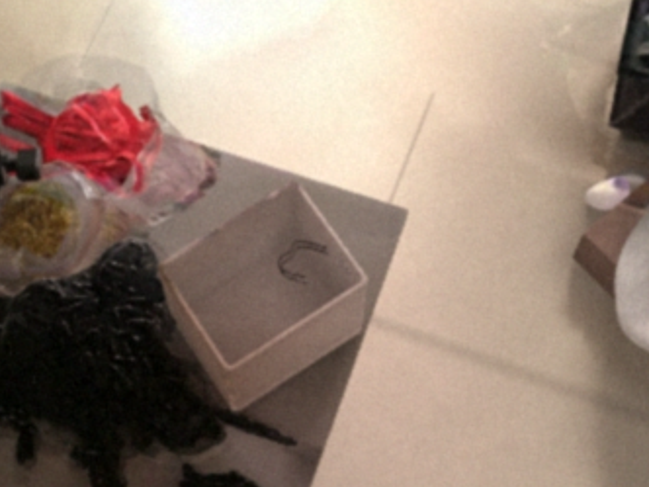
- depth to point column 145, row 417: 230 centimetres
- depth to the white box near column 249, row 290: 241 centimetres
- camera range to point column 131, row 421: 230 centimetres
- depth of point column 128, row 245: 242 centimetres
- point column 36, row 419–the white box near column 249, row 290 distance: 43 centimetres
